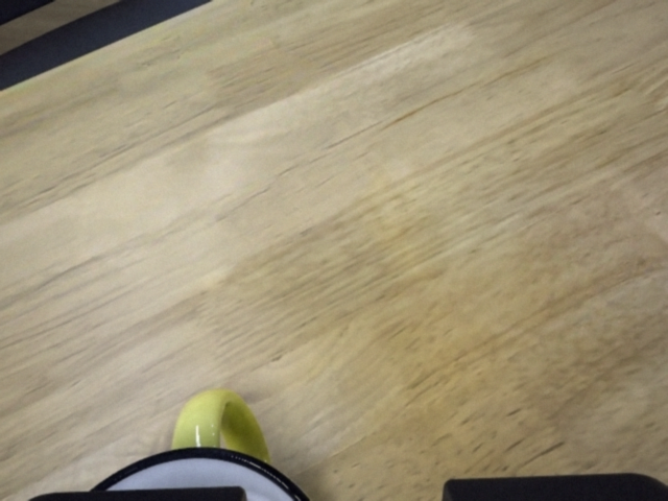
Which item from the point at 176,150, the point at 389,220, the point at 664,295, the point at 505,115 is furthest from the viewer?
the point at 176,150

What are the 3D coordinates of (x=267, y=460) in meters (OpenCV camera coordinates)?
(-0.025, 0.080, 0.214)

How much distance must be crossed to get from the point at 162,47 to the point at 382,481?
0.315 meters

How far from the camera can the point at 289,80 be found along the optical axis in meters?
0.355

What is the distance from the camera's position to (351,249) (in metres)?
0.285

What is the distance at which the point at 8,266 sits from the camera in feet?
1.017

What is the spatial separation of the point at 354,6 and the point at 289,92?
86 millimetres

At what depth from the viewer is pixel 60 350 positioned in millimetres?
279

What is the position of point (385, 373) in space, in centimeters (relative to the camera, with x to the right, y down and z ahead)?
(2.3, 5.4, 25.0)

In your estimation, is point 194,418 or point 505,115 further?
point 505,115

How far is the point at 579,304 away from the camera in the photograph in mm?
254

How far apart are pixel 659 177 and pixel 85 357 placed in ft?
0.972

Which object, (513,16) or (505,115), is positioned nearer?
(505,115)

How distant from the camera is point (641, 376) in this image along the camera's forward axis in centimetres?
23.5

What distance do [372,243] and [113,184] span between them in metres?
0.159

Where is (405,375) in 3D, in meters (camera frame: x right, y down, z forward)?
(0.031, 0.055, 0.249)

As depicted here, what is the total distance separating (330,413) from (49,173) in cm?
22.8

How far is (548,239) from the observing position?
10.76 inches

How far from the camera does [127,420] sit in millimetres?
256

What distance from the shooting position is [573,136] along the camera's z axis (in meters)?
0.303

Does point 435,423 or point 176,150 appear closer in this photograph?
point 435,423

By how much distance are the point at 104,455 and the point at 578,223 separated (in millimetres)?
244

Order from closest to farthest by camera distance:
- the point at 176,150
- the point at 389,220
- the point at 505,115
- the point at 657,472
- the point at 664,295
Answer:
1. the point at 657,472
2. the point at 664,295
3. the point at 389,220
4. the point at 505,115
5. the point at 176,150
